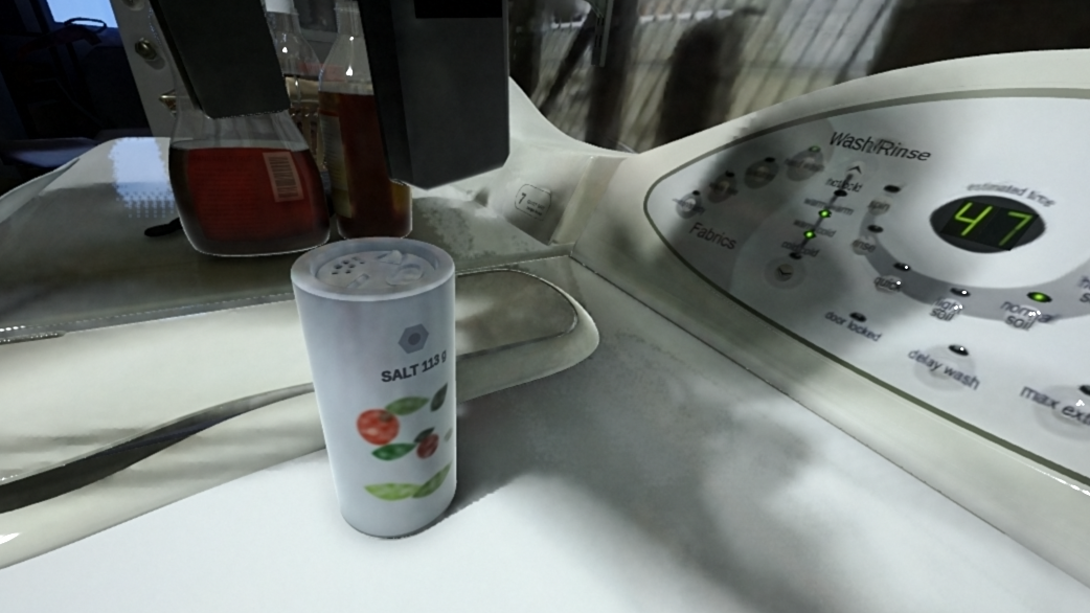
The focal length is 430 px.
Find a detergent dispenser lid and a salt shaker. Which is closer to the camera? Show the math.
Detergent dispenser lid: pixel (183, 372), depth ≈ 18.2 cm
Salt shaker: pixel (353, 286), depth ≈ 10.6 cm
Depths: 10.6 < 18.2
Answer: salt shaker
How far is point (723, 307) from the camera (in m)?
0.259
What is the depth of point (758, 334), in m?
0.240
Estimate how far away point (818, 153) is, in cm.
23.9
